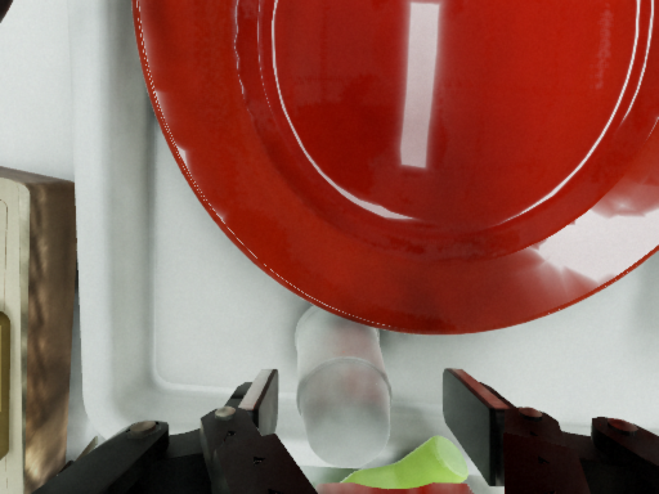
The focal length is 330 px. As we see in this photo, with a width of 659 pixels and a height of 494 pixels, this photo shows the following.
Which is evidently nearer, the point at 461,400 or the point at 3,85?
the point at 461,400

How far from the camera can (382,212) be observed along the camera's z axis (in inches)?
6.37

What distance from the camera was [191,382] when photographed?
0.18m

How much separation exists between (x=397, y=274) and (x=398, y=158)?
2.17 inches

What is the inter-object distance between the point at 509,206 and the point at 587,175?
0.04 meters

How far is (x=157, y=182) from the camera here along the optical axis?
156 millimetres

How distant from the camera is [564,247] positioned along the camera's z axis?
6.13 inches

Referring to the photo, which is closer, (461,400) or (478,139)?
(461,400)

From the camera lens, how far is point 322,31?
14.1cm

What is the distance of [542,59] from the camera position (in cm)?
14.7

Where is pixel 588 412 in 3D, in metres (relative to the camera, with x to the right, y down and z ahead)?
(0.157, 0.100, 0.197)

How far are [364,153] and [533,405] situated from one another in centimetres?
17.9

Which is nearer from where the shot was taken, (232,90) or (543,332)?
(232,90)

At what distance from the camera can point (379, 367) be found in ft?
0.42

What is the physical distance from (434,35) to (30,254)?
0.647 feet

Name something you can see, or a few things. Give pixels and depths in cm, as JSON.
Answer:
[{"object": "small shaker bottle", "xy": [323, 341], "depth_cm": 13.9}]

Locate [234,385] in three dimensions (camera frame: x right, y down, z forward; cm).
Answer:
(-5.3, 7.8, 18.3)

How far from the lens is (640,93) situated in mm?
150
